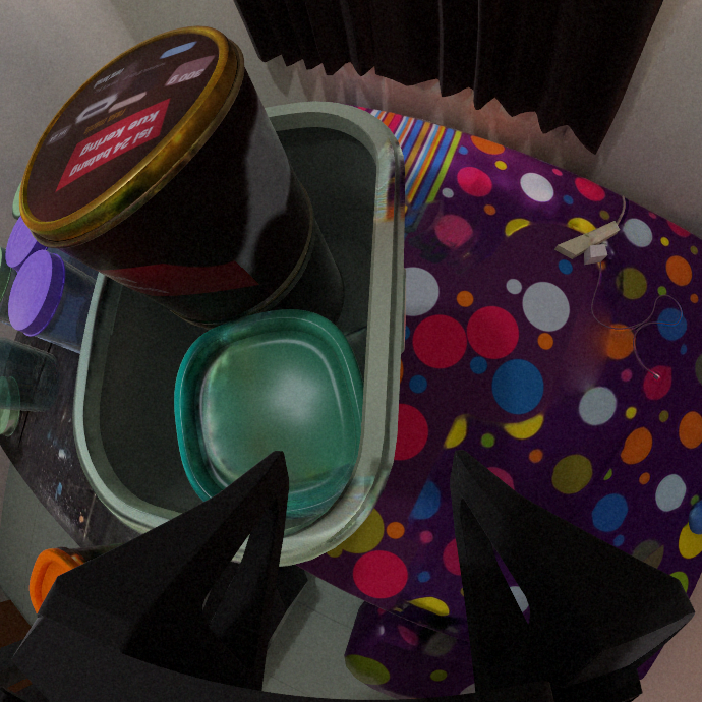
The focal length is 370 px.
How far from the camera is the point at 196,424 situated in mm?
231

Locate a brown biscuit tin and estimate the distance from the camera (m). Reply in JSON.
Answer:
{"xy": [221, 266], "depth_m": 0.176}

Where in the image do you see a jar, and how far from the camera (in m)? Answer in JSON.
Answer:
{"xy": [8, 362], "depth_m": 0.321}

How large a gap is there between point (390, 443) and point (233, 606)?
0.11m

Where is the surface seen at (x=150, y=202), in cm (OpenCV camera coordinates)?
(-7.4, -5.4, 11.6)

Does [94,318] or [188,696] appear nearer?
[188,696]

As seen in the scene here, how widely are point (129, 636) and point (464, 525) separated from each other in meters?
0.08

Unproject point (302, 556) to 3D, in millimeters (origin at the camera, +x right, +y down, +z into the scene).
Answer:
(-25, 102, 166)

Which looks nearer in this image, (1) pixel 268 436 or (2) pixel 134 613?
(2) pixel 134 613

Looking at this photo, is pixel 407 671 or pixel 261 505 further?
pixel 407 671

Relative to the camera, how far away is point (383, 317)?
0.18m

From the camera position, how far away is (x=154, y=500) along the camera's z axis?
0.21m

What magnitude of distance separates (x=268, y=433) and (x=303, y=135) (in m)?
0.22

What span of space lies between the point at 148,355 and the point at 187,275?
141mm

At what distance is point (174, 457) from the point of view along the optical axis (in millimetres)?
281

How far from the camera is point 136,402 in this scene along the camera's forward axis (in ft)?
0.85

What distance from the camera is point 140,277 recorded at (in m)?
0.16

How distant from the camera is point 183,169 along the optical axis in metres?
0.12

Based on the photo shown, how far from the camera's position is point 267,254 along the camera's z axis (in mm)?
197

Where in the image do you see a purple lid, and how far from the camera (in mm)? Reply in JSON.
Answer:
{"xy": [30, 312], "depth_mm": 292}
